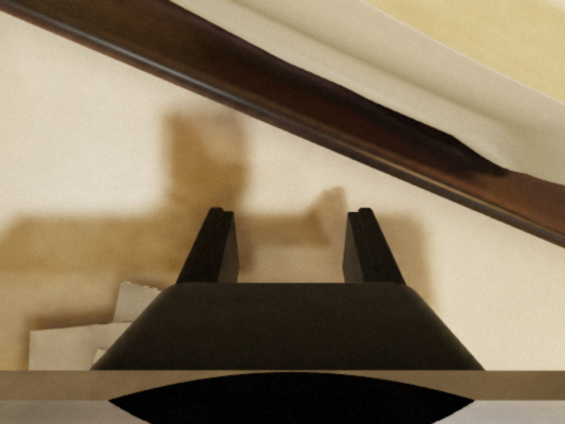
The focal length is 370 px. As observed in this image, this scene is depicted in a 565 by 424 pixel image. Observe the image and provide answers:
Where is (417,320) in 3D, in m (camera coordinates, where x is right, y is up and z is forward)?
(0.009, -0.007, 0.025)

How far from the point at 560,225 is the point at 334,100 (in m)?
0.079

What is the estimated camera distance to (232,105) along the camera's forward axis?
11.0 cm

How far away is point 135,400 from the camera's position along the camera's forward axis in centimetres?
1.7

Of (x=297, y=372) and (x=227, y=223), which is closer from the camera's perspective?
(x=297, y=372)

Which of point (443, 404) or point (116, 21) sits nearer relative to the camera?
point (443, 404)

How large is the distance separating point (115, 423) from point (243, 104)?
10.2 cm

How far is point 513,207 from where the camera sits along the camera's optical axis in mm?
109

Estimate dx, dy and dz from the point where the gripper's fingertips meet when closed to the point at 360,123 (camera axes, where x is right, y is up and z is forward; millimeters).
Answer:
(22, 36, 0)

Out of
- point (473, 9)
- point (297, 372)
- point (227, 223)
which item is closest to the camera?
point (297, 372)

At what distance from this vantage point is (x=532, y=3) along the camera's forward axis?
0.058 metres

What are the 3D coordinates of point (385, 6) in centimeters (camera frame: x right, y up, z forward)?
(2.1, 4.3, 7.6)

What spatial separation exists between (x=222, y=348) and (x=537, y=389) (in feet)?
0.051

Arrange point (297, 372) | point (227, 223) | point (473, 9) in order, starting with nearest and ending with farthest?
point (297, 372) → point (473, 9) → point (227, 223)

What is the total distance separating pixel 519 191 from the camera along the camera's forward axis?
115 millimetres

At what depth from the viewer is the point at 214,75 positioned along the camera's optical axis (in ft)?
0.359

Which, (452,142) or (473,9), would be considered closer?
(473,9)

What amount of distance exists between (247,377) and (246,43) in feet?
0.410

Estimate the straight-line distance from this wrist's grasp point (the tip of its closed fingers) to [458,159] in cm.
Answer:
6.0

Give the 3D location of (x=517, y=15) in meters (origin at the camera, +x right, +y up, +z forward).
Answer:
(0.040, 0.034, 0.062)

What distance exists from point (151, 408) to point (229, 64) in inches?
4.50

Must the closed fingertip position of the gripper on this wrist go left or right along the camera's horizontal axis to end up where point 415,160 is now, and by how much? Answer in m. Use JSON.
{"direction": "right", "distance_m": 0.037}

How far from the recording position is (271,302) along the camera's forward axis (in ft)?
0.091

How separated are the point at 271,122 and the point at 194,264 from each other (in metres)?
0.048

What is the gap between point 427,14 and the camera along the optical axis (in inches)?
2.86

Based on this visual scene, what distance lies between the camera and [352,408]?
0.66 inches
